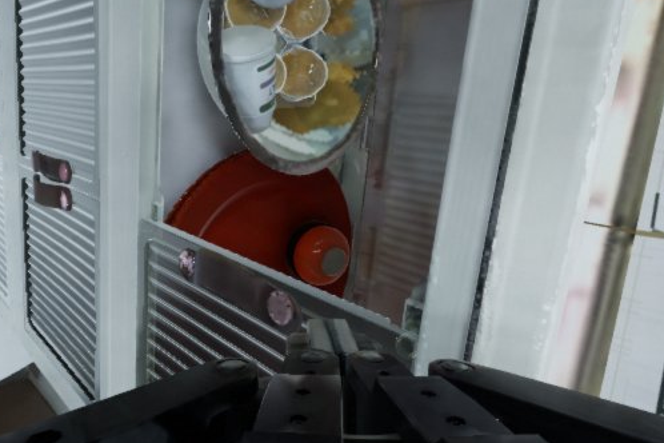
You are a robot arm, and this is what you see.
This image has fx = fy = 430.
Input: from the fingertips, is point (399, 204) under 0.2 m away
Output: No
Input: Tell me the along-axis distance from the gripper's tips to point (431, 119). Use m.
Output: 0.295 m in the pointing direction.
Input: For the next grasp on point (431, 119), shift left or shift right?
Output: Right, judging by the image.
